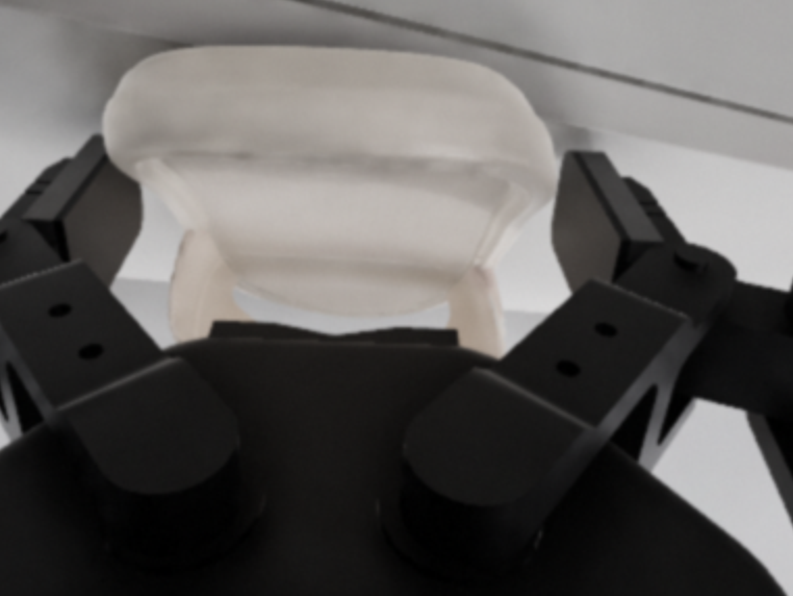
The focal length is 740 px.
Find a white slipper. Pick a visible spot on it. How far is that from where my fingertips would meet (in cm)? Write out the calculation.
Where the fingertips would meet: pixel (349, 172), depth ≈ 15.6 cm
White slipper: pixel (338, 203), depth ≈ 16.5 cm
Ahead = object depth − fingertip depth = 16.5 − 15.6 = 0.9 cm
Right of the fingertips ≈ -0.3 cm
Down from the fingertips ≈ 0.6 cm
Straight-line distance = √(ahead² + right² + down²) = √(0.9² + (-0.3)² + 0.6²) = 1.1 cm
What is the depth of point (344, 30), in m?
0.121
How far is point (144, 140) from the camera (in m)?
0.101
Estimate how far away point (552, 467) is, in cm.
6.3
